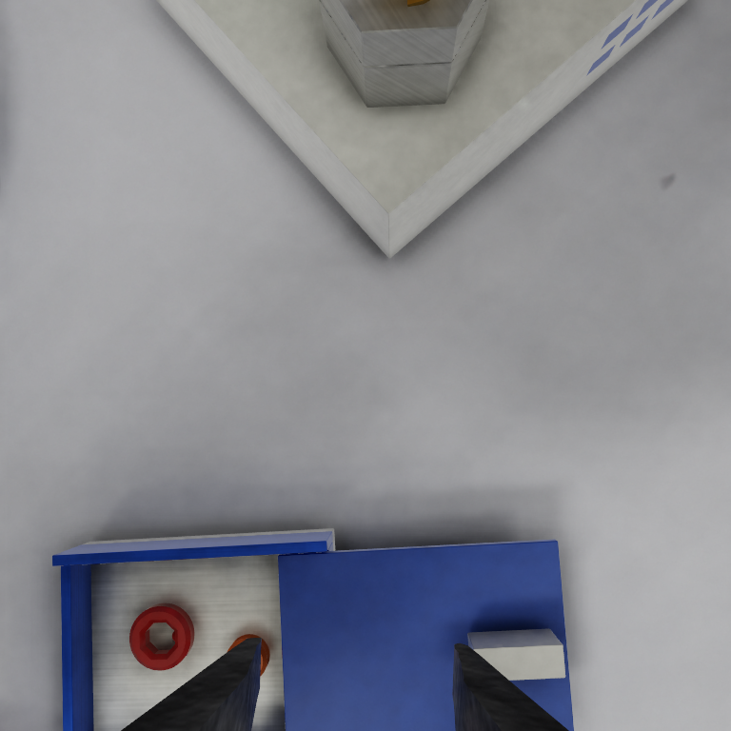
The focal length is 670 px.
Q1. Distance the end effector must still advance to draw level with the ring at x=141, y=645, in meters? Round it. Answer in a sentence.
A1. Depth-wise, along the approach, the ring at x=141, y=645 lies in front of the fingers by 0.07 meters.

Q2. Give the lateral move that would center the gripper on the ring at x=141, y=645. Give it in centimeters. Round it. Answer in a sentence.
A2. Relative to the jaws, the side-to-side position of the ring at x=141, y=645 is 6 centimeters left.

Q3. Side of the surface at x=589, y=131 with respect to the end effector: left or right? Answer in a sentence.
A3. Relative to my fingers, the surface at x=589, y=131 is on my right.

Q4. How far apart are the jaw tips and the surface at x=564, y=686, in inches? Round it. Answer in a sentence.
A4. Measured at the fingertips, my distance to the surface at x=564, y=686 is 3 inches.

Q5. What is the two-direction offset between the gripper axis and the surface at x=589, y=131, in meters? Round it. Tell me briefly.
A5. You'd move 0.07 meters right and 0.12 meters up.

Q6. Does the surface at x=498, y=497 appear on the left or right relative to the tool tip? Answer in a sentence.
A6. Aligning the TCP with the surface at x=498, y=497 requires a shift to the right.

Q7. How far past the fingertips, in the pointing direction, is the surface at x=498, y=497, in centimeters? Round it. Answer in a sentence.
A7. Counting only the direction the gripper points, the surface at x=498, y=497 is ahead of the jaw tips by 8 centimeters.

